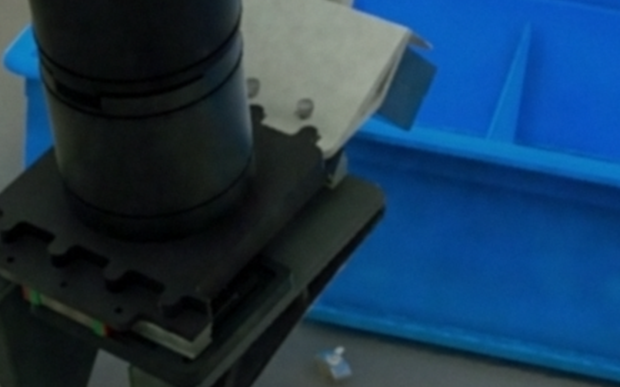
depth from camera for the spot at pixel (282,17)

66 cm

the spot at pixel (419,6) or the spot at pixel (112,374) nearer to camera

The spot at pixel (112,374)

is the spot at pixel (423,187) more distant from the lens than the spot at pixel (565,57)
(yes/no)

No

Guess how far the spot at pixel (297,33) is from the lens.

65 cm

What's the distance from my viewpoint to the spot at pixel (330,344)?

77 cm

